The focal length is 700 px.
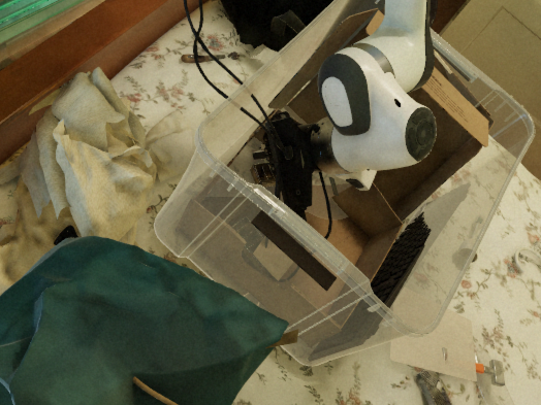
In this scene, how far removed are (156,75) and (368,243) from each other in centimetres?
47.0

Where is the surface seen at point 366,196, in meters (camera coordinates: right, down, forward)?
(0.161, -0.010, 1.186)

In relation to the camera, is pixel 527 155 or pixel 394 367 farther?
pixel 527 155

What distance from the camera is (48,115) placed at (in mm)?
955

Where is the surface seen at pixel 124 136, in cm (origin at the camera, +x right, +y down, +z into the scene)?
(-21.4, -9.7, 102.5)

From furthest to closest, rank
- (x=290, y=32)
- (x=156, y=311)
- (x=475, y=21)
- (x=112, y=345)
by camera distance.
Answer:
(x=475, y=21) → (x=290, y=32) → (x=156, y=311) → (x=112, y=345)

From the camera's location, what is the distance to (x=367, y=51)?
0.924m

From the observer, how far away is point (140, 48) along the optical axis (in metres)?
1.258

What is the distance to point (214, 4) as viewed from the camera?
4.518 feet

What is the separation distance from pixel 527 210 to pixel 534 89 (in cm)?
137.9

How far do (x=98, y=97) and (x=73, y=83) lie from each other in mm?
62

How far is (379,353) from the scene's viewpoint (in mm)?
1091

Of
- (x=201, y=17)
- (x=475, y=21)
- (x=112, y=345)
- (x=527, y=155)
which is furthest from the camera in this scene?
(x=527, y=155)

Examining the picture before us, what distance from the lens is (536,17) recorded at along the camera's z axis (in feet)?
8.234

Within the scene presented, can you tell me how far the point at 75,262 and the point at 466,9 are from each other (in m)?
2.253

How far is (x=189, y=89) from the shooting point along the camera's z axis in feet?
4.013

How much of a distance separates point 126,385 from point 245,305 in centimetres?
18.1

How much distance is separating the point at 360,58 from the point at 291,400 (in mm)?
487

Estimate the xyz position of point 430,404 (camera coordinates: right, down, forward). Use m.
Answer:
(0.243, 0.309, 1.078)

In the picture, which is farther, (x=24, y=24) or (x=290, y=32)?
(x=290, y=32)

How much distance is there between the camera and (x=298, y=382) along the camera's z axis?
102.4cm

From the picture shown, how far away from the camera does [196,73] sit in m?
1.248

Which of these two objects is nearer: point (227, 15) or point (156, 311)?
point (156, 311)
